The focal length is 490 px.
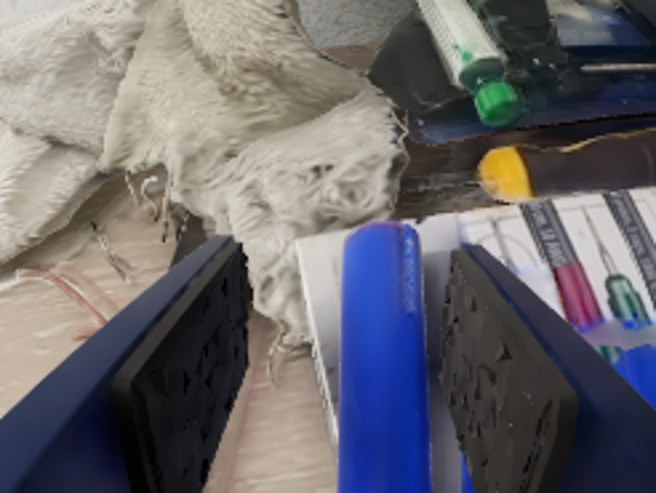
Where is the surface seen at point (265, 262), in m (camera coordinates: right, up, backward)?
(-0.016, -0.004, -0.127)

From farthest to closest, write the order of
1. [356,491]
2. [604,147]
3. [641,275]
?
[604,147] → [641,275] → [356,491]

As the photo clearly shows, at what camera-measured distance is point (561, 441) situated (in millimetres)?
37

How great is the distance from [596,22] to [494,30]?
5.6cm

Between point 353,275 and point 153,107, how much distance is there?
8.4 centimetres

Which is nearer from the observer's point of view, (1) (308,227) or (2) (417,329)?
(2) (417,329)

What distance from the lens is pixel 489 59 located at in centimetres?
13.4

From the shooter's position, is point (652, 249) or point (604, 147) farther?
point (604, 147)

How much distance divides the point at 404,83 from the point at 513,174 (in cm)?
4.4

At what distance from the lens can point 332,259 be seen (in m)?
0.120

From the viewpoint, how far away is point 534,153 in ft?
0.475

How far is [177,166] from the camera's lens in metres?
0.136

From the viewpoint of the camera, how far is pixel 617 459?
2.9 centimetres

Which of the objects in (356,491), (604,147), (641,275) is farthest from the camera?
(604,147)

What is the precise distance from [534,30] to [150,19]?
0.422ft

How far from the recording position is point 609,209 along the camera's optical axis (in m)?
0.131

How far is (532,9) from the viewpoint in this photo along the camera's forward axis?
0.158 metres

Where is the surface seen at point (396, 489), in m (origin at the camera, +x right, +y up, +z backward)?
(0.012, -0.041, -0.075)

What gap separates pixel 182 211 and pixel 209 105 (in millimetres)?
38

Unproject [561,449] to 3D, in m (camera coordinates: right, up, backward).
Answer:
(0.021, -0.017, -0.037)

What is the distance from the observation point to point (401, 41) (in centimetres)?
15.8

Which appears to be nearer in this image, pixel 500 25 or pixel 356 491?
pixel 356 491

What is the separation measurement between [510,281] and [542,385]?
26 mm
